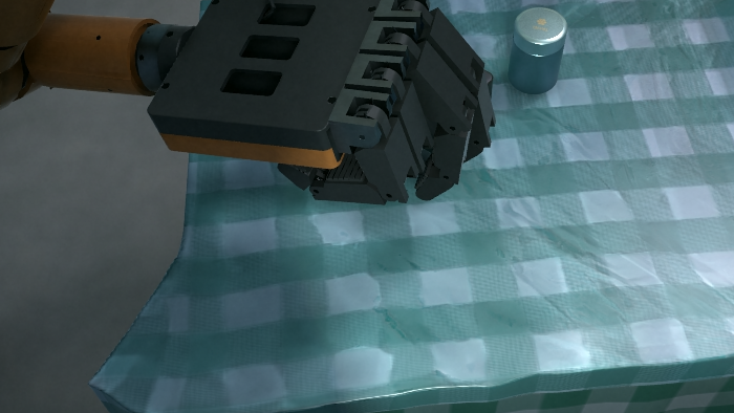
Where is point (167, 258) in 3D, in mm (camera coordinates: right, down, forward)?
(-346, 90, 1457)

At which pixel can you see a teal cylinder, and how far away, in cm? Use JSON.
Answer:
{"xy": [525, 74], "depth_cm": 71.2}

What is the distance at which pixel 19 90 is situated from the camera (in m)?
0.586

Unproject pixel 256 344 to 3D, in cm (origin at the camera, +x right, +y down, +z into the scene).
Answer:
(-8.0, 9.9, 60.5)

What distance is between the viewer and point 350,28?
0.510 meters

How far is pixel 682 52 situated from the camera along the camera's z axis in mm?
750

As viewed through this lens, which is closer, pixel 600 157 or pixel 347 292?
pixel 347 292

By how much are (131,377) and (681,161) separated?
45.8cm

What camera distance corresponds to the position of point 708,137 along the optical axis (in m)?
0.694

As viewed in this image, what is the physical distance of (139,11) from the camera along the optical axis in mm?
1821

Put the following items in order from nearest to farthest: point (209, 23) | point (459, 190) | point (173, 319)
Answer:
point (209, 23) → point (173, 319) → point (459, 190)

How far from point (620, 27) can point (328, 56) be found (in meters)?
0.380

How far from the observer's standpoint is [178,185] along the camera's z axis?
1547 mm

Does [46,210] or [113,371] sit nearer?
[113,371]

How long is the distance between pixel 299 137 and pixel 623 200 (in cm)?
30.8

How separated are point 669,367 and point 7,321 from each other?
115.2 centimetres

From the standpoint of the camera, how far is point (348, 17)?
51.7 centimetres

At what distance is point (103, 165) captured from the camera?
62.29 inches
